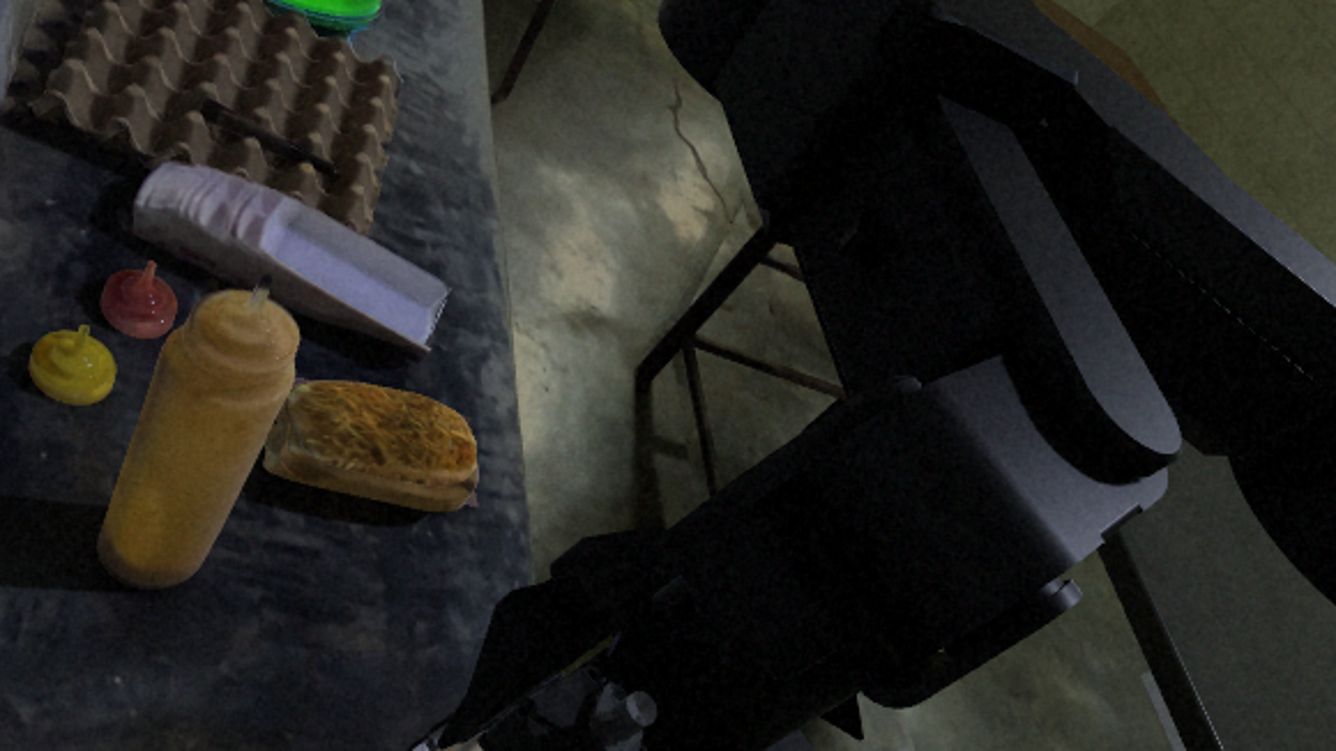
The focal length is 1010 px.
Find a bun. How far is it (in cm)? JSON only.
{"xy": [436, 441], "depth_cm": 79.4}
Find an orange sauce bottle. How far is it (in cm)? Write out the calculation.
Location: (160, 473)
Edge pixels: (129, 445), (243, 483)
Span in pixels = √((243 - 129)² + (483 - 445)²) = 120 px
Actual span ≈ 6.6 cm
Depth = focal length × actual span / span in pixels = 1010 × 6.6 / 120 = 55.5 cm
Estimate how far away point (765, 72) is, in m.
0.396
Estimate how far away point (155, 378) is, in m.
0.542
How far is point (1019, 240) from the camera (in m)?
0.312
